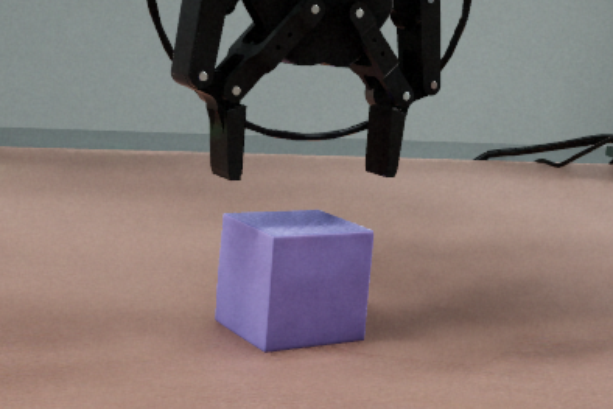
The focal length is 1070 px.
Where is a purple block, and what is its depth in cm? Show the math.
Position in the image: (305, 262)
Edges: (217, 275), (368, 287)
Span in the image = √((368 - 217)² + (287 - 275)²) = 151 px
Physical span ≈ 8.3 cm
Distance from the camera = focal length · physical span / span in the image = 1070 · 8.3 / 151 = 58.8 cm
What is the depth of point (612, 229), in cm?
95.4
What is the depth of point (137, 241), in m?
0.76
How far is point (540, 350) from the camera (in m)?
0.58
